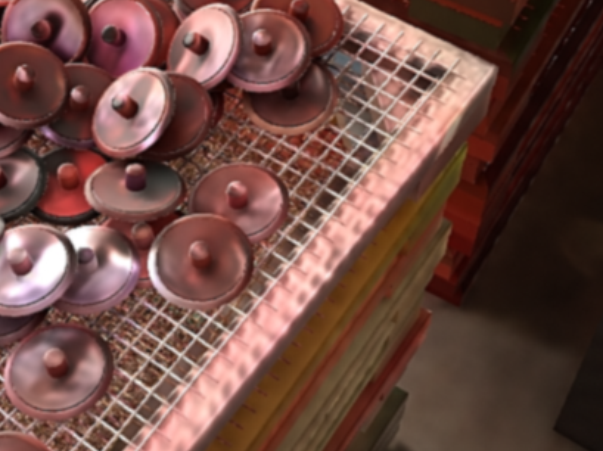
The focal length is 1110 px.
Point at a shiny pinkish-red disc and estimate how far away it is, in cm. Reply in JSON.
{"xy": [151, 99], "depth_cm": 77.8}
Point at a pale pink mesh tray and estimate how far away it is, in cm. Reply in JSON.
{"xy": [407, 92], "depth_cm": 83.8}
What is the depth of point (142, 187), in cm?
76.4
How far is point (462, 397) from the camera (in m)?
1.467
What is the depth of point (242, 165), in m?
0.782
